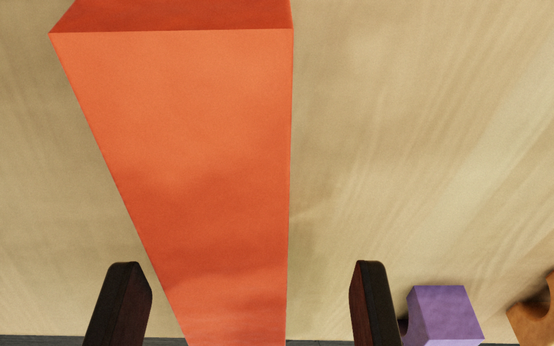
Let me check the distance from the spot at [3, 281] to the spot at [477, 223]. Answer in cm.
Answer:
I get 29.6 centimetres.
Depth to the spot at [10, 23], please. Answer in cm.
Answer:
Close to 13.0 centimetres.
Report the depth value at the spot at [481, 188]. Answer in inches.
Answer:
Roughly 7.8 inches from the viewpoint.
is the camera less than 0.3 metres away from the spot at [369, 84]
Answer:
Yes.
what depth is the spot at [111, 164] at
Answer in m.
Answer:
It's about 0.076 metres away.
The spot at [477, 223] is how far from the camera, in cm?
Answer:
Somewhere near 22.0 centimetres.
